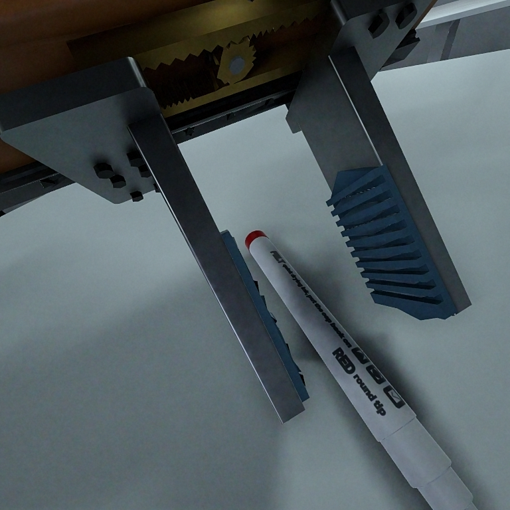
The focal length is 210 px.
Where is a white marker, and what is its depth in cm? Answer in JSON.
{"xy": [453, 493], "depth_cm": 4.3}
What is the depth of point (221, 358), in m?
0.083
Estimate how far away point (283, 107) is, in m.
0.367
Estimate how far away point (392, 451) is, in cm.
5.0
